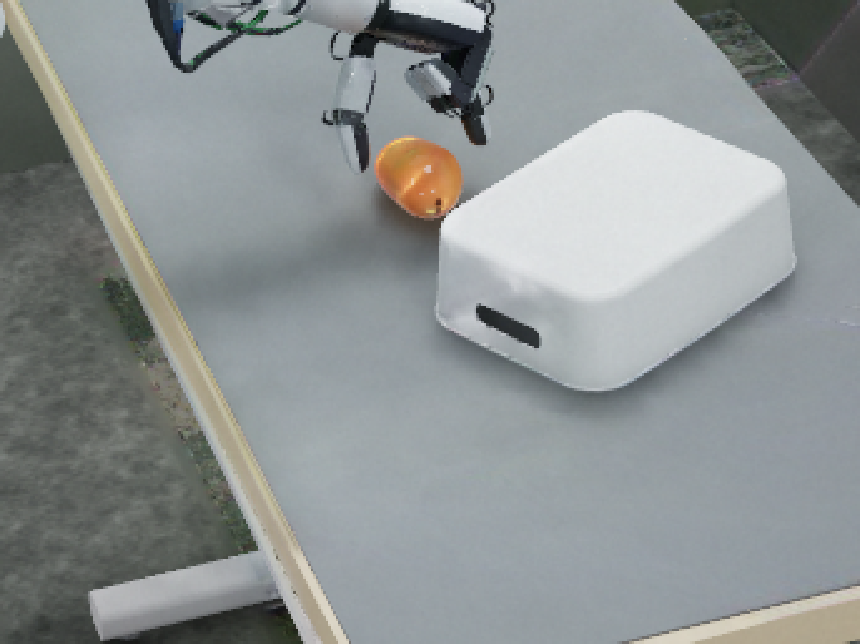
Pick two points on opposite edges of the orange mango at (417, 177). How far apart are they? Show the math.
Physical span ≈ 6.6 cm
Edge pixels: (395, 200), (446, 149)
Apparent span = √((446 − 395)² + (200 − 149)²) = 72 px
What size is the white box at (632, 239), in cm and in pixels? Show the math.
Physical span ≈ 29.4 cm
Edge pixels: (472, 340), (764, 157)
Apparent span = √((764 − 472)² + (340 − 157)²) = 345 px
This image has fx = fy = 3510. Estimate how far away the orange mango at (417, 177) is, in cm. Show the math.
Depth = focal length × physical span ÷ apparent span = 3510 × 6.6 ÷ 72 = 321.8 cm
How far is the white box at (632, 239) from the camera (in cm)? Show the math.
Depth = focal length × physical span ÷ apparent span = 3510 × 29.4 ÷ 345 = 299.1 cm
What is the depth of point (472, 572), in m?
2.654
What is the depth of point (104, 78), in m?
3.334
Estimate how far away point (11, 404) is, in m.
4.221
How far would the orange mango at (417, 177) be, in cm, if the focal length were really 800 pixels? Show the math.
Depth = focal length × physical span ÷ apparent span = 800 × 6.6 ÷ 72 = 73.3 cm
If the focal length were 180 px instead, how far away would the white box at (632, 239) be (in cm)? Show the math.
Depth = focal length × physical span ÷ apparent span = 180 × 29.4 ÷ 345 = 15.3 cm
